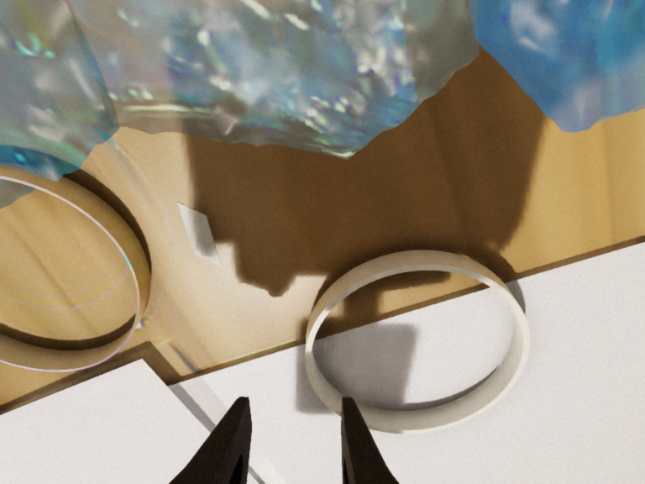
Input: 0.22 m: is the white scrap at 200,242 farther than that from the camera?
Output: No.
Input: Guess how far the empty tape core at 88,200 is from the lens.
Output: 0.134 m.
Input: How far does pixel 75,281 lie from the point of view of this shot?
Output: 0.155 m.
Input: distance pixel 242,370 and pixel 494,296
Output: 0.101 m.
